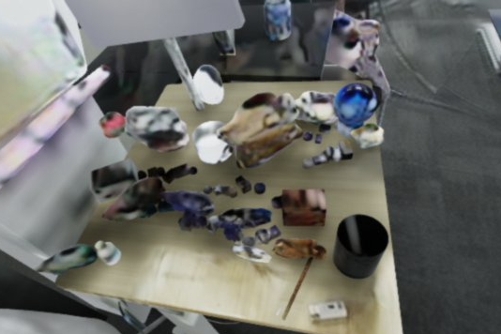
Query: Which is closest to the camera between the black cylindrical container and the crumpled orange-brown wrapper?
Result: Out of the black cylindrical container and the crumpled orange-brown wrapper, closest to the camera is the black cylindrical container.
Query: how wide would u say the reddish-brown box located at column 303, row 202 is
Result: The reddish-brown box located at column 303, row 202 has a width of 0.082 metres.
